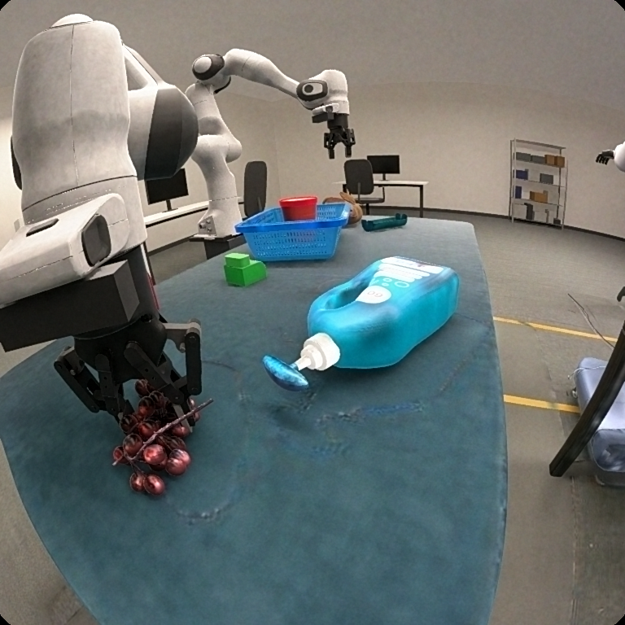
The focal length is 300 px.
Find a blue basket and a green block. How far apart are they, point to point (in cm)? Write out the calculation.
Blue basket: pixel (274, 227), depth ~ 63.6 cm
Green block: pixel (249, 271), depth ~ 58.1 cm
Offset in the image plane ~ 11.3 cm
Depth offset = 63.6 - 58.1 = 5.5 cm
Distance = sqrt(offset in the image plane**2 + depth offset**2) = sqrt(11.3**2 + 5.5**2) = 12.6 cm
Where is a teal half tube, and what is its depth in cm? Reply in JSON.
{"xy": [368, 228], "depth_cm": 94.9}
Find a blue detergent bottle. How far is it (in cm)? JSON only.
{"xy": [405, 295], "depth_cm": 30.6}
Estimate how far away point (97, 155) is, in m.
0.125
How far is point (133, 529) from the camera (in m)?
0.154
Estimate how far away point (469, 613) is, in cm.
9.2
